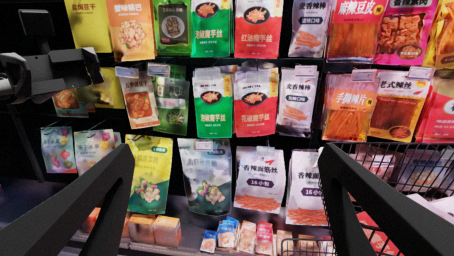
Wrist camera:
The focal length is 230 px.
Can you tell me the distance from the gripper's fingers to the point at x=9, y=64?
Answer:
Close to 0.419 m.
